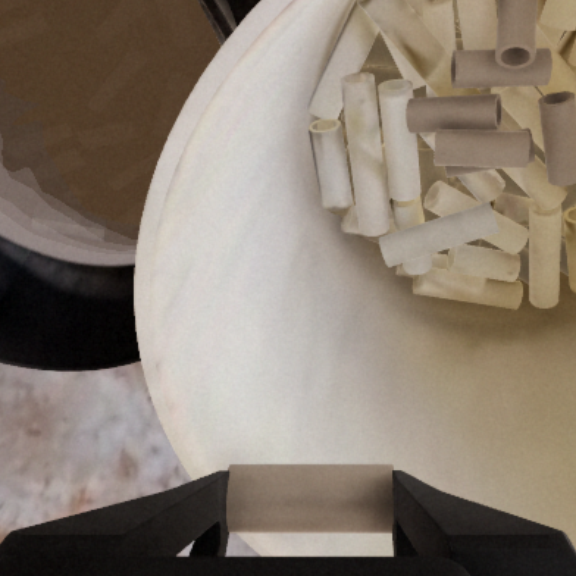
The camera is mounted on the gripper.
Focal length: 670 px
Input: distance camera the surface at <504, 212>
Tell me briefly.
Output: About 37.2 centimetres.
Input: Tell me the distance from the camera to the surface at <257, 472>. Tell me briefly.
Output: 17.6 centimetres, roughly.
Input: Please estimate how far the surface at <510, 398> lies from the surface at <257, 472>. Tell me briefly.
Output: Close to 20.6 centimetres.
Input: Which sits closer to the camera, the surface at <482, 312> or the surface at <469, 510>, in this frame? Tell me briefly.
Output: Pretty sure it's the surface at <469, 510>.
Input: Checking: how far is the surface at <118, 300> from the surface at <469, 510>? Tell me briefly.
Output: 32.2 centimetres
